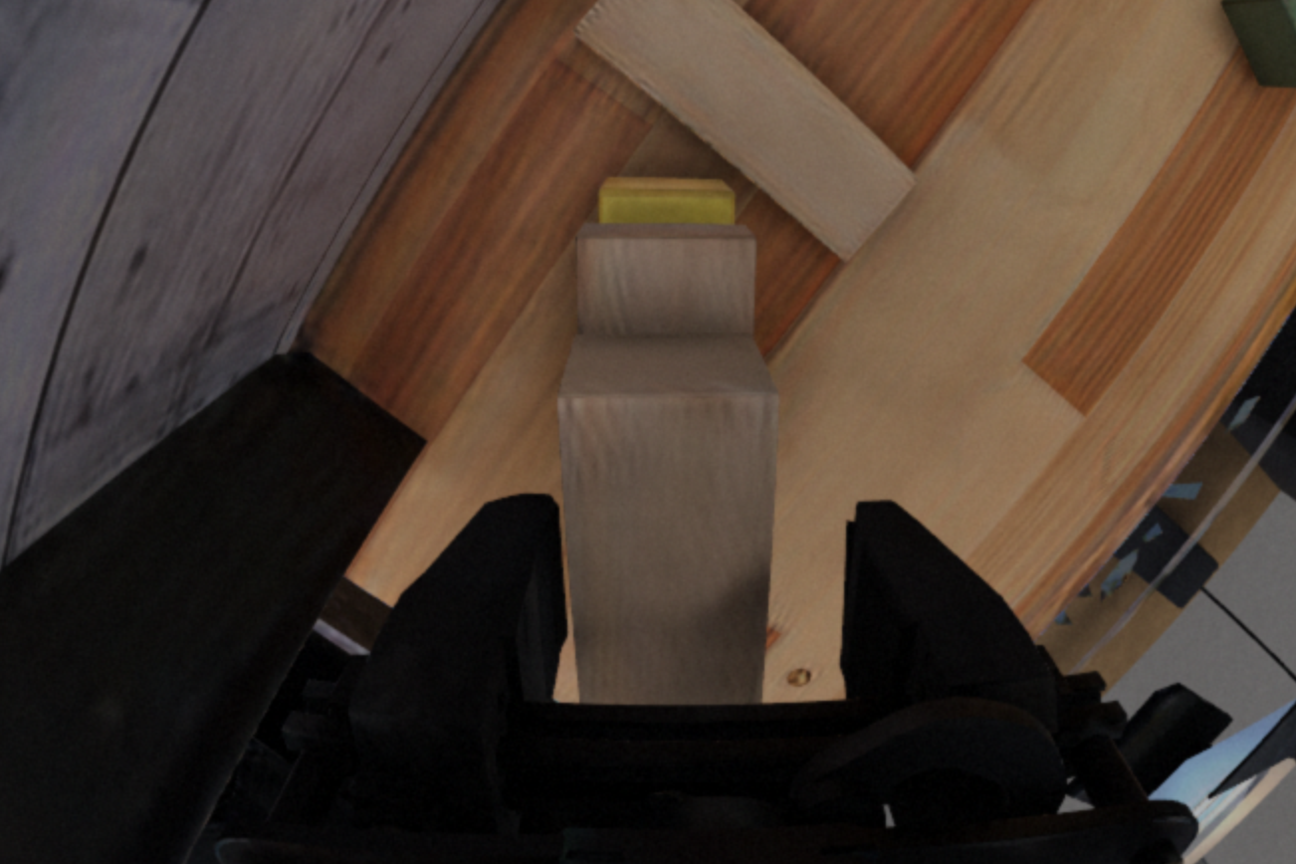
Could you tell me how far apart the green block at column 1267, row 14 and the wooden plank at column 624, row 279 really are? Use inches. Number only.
7.6

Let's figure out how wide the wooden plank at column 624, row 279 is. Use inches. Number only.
0.7

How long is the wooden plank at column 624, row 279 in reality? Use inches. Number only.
1.1

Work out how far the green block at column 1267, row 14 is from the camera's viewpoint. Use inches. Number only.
6.6

